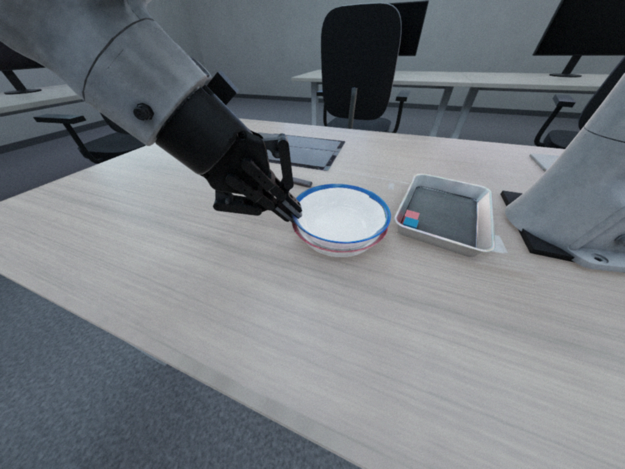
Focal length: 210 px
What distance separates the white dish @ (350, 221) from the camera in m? 0.334
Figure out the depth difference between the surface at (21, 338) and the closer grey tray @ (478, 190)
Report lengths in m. 0.559
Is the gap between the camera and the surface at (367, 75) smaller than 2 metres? Yes
